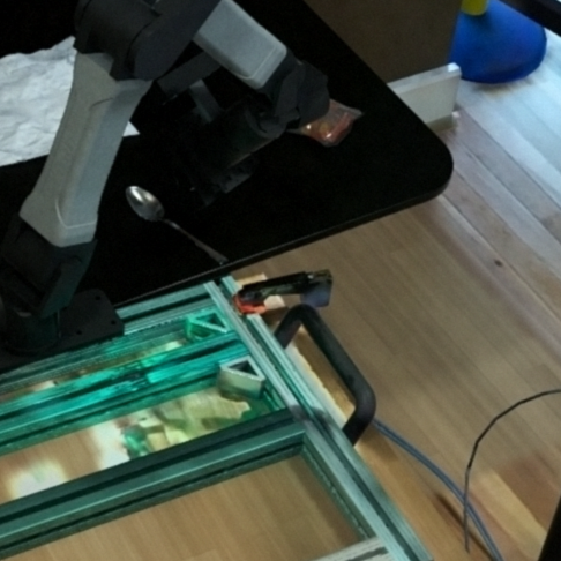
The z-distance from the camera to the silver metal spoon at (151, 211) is 2.2 m.
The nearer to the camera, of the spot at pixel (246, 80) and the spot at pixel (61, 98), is the spot at pixel (246, 80).
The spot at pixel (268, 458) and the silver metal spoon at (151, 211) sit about 0.5 m from each other.
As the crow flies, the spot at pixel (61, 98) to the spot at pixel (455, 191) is 1.3 m.
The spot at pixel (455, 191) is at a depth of 3.5 m.
